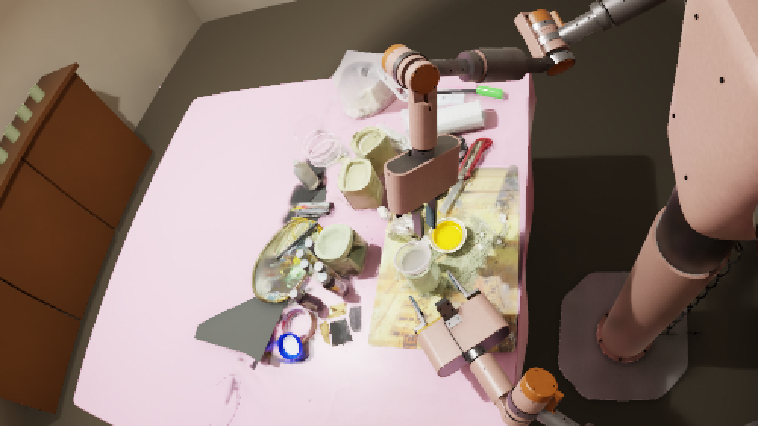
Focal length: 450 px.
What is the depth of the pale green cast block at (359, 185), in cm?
104.4
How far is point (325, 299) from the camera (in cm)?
95.4
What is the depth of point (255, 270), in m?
1.02
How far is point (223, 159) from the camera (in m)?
1.28
